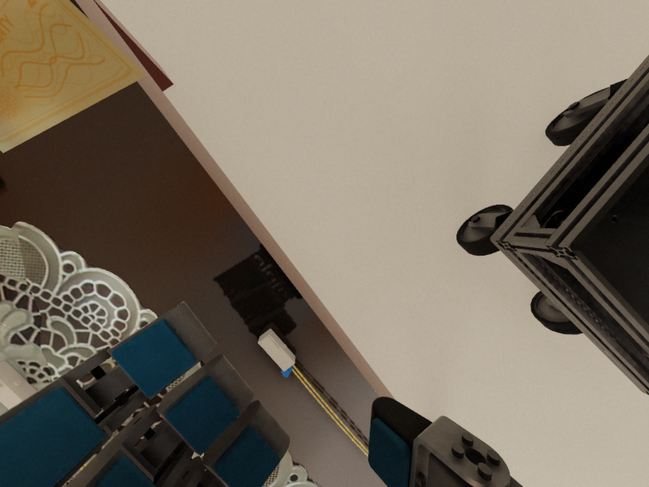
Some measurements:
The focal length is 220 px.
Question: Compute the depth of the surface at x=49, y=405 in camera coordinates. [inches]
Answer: about 2.7 in

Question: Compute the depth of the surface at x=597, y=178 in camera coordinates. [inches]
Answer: about 16.1 in

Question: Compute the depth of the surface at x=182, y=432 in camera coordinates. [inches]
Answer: about 3.5 in

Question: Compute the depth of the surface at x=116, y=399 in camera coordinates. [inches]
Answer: about 3.5 in

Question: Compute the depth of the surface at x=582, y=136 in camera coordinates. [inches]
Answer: about 15.7 in

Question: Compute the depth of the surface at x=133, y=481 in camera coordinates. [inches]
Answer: about 3.0 in

